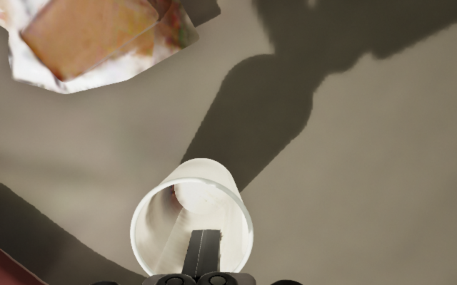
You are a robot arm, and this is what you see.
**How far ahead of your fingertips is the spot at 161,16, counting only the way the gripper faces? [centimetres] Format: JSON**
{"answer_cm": 4.9}

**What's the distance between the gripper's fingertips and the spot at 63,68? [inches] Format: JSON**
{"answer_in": 4.3}

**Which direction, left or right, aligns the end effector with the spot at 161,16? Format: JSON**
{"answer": "left"}

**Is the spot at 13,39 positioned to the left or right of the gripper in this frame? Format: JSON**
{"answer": "left"}

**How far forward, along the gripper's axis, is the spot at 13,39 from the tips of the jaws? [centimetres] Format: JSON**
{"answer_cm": 5.2}

